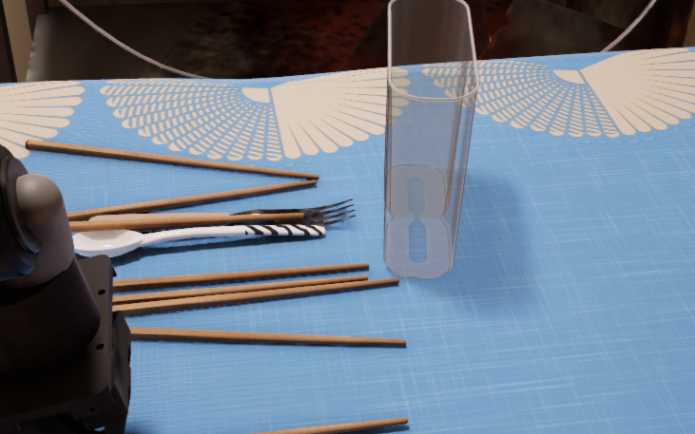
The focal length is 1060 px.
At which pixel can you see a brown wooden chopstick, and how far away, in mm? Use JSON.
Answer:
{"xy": [181, 220], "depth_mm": 744}

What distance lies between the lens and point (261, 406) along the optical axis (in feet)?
2.068

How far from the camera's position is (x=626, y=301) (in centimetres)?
71.2

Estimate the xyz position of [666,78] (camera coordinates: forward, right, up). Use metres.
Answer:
(0.952, 0.290, 0.126)

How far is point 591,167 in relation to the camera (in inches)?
32.92

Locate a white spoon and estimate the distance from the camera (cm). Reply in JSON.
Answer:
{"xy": [82, 243], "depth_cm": 73.3}

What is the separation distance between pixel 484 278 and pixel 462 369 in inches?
3.53

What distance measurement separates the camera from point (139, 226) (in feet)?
2.426

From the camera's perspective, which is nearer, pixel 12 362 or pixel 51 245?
pixel 51 245

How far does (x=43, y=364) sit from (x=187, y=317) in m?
0.187

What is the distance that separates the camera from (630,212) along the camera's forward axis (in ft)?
2.595

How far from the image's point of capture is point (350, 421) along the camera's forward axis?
623mm

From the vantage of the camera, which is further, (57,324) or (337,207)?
(337,207)

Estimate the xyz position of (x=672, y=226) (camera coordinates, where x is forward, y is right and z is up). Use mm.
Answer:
(778, 241, -7)

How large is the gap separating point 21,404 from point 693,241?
490 mm

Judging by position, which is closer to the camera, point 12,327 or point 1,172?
point 1,172

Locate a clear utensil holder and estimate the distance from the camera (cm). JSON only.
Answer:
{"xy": [442, 141], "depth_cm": 65.1}

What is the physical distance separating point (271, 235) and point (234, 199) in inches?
2.03

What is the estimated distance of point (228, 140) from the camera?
2.800ft

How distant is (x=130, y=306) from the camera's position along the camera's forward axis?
2.255ft
